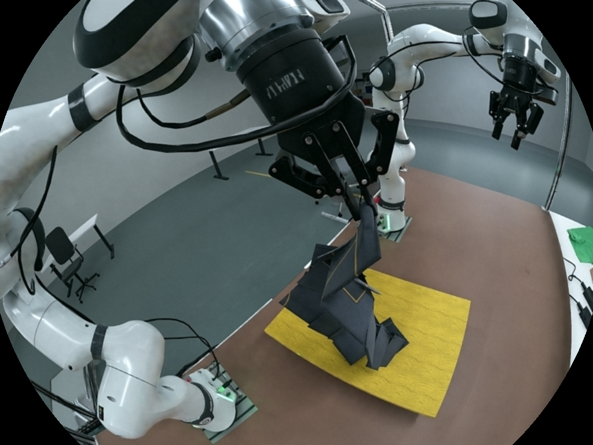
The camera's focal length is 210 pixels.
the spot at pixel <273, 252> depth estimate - 2132 mm.
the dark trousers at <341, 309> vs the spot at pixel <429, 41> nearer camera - The dark trousers at <341, 309>.
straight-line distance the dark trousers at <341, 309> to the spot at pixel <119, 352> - 379 mm.
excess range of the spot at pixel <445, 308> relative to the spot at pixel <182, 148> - 375 mm.
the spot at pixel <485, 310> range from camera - 489 mm.
